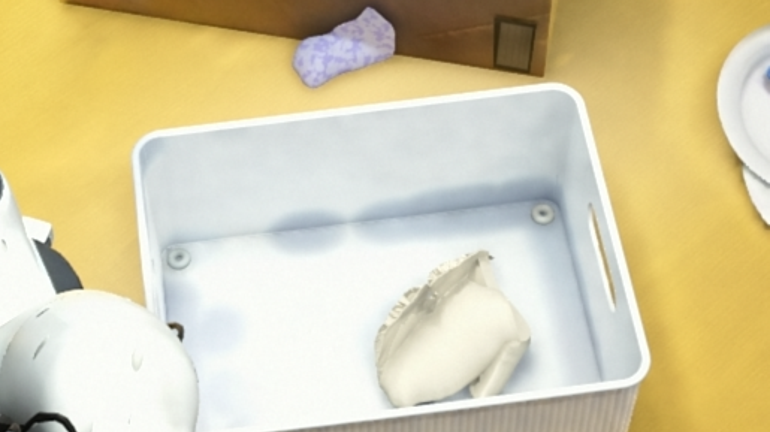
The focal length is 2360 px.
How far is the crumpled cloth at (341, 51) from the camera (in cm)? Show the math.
Actual size: about 10.1 cm
Endpoints: (297, 74), (391, 26)
Apparent size = sqrt((391 - 297)^2 + (74 - 26)^2) = 106 px
Distance = focal length * actual size / apparent size = 2360 * 10.1 / 106 = 224.9 cm
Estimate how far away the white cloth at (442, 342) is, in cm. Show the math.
Actual size: about 12.9 cm
Endpoints: (377, 376), (514, 306)
Apparent size = sqrt((514 - 377)^2 + (376 - 306)^2) = 154 px
Distance = focal length * actual size / apparent size = 2360 * 12.9 / 154 = 197.7 cm
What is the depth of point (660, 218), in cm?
209.3
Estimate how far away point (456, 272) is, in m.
2.001
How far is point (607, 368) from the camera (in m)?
1.957
